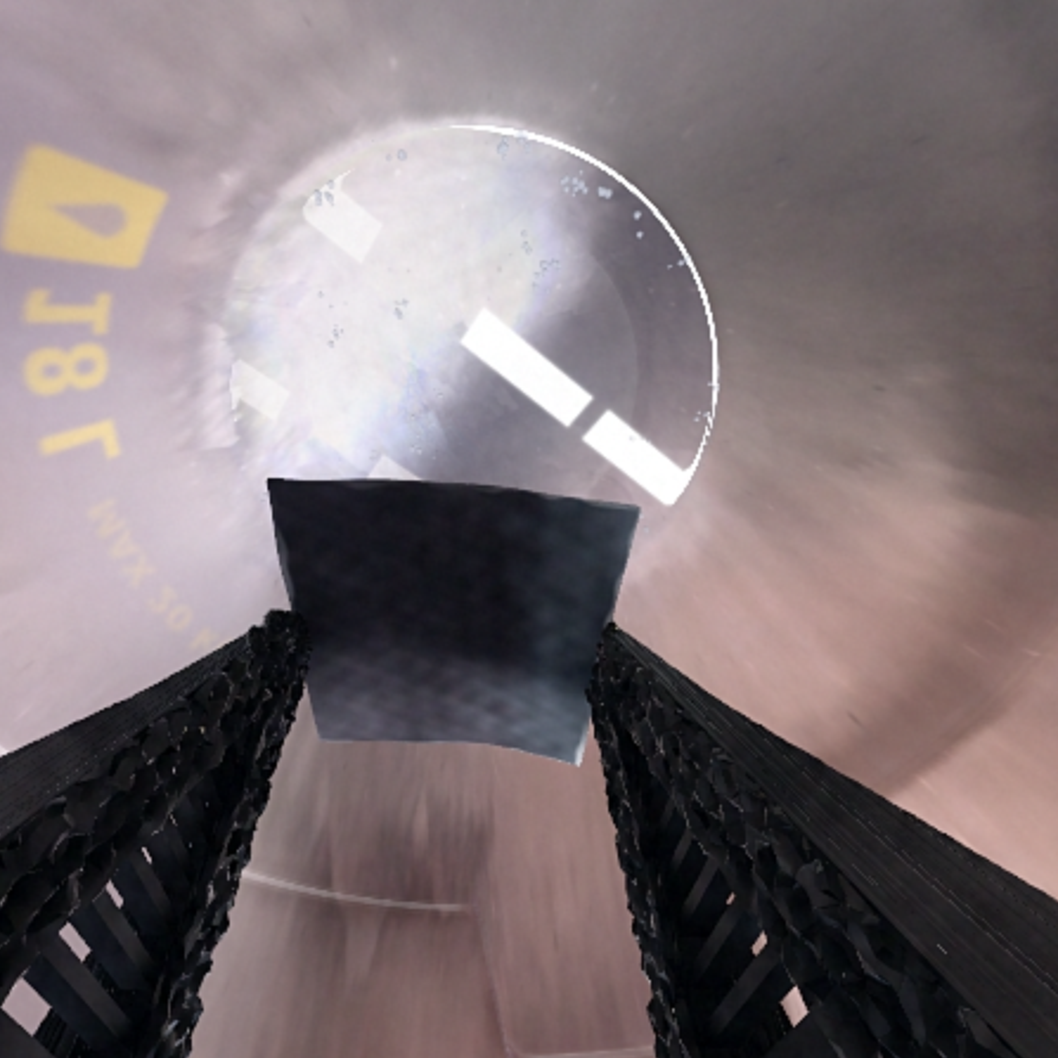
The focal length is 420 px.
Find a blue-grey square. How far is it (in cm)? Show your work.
Location: (498, 576)
Edges: (288, 600), (600, 632)
Size in pixels = √((600 − 288)² + (632 − 600)²) = 314 px
Physical size ≈ 6.6 cm
Distance from the camera = focal length × physical size / size in pixels = 420 × 6.6 / 314 = 8.8 cm
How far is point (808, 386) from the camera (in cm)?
16.1
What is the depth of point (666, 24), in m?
0.103
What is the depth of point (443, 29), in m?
0.119
